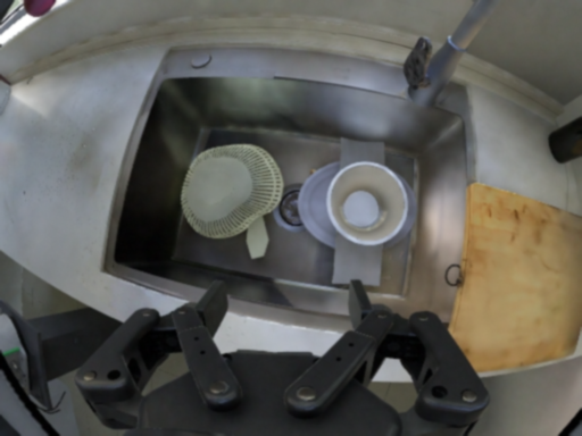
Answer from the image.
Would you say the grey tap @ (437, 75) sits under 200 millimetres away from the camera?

No

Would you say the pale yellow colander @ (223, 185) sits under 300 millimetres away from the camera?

No

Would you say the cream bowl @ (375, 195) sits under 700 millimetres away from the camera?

Yes

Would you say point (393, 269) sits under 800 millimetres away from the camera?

Yes

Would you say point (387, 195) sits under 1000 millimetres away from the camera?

Yes

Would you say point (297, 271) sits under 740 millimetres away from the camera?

Yes

